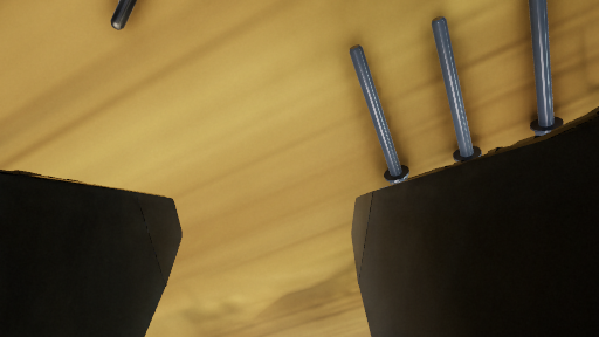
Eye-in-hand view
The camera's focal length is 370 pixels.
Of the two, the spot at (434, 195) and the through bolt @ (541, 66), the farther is the through bolt @ (541, 66).
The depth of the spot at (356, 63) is 12 centimeters.
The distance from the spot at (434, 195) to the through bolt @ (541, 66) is 12 centimeters.
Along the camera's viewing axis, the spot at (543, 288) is 2 centimeters out.
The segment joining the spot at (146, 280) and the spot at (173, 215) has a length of 2 centimeters.
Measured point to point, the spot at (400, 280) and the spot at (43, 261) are 4 centimeters apart.
